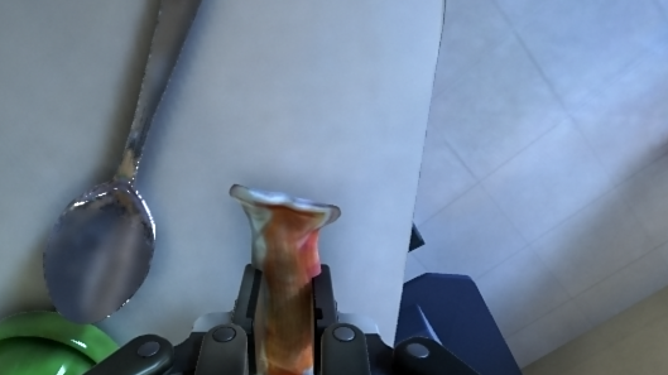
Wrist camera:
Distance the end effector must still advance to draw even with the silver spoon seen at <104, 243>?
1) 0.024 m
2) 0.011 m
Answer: 2) 0.011 m
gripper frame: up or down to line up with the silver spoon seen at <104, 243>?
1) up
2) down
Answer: 1) up
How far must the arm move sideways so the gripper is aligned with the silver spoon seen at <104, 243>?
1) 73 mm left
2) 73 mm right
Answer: 1) 73 mm left
